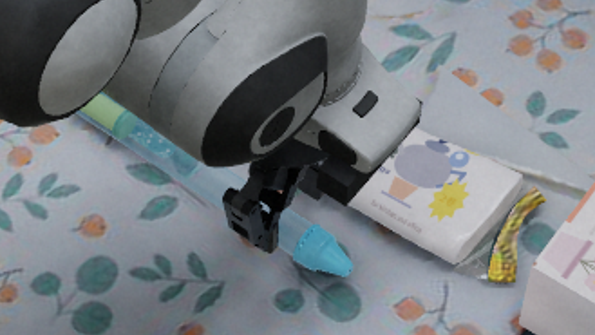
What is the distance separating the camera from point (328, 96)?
4.902 feet

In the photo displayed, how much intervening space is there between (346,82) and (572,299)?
25.6 centimetres

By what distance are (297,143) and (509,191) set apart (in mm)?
241

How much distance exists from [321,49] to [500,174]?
34.9 centimetres

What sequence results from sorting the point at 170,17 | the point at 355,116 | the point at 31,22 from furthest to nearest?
the point at 355,116
the point at 170,17
the point at 31,22

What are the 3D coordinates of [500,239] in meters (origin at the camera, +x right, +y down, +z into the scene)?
(0.157, 0.056, 1.713)

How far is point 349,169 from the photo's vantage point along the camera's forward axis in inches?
59.65

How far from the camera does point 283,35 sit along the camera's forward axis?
4.571 feet

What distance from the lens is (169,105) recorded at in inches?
54.92

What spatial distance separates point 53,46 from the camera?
994 millimetres

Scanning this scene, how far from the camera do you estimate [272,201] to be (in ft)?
5.314

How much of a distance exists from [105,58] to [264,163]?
560mm

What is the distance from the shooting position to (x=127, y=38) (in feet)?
3.394

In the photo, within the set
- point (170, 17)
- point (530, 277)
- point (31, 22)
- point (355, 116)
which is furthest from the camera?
point (530, 277)

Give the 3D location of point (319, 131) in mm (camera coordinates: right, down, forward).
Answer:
(15, -25, 1503)

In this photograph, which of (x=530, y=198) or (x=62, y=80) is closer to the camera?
(x=62, y=80)

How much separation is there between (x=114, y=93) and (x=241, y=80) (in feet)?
0.315

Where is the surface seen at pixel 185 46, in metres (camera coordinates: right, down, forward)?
(-0.071, -0.076, 1.390)

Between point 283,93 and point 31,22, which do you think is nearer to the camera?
point 31,22

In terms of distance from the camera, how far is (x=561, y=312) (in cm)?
163.6

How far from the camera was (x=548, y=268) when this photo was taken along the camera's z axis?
1615 mm

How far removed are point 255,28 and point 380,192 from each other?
35.4 cm
